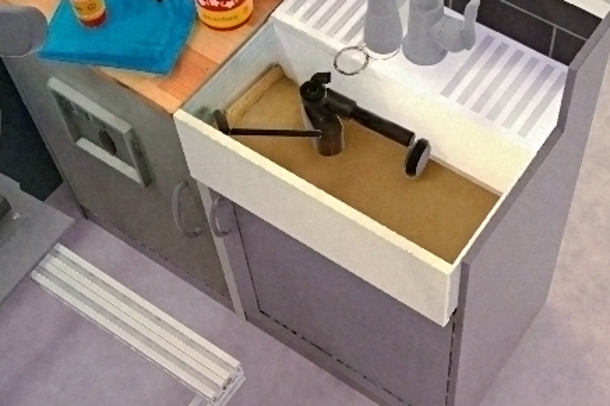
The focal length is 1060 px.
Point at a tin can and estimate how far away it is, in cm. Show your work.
Location: (242, 7)
Opposite edges: (198, 11), (252, 6)
Span in the image = √((252 − 198)² + (11 − 6)²) = 54 px
Actual span ≈ 5.9 cm
Distance from the camera = focal length × actual span ÷ span in the image = 1060 × 5.9 ÷ 54 = 115.8 cm
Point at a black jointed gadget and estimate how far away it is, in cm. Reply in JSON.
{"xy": [314, 105], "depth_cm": 115.0}
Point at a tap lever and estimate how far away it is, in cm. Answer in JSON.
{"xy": [459, 32], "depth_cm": 106.7}
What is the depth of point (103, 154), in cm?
133.9
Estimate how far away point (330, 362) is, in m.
1.429
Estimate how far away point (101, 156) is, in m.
1.337
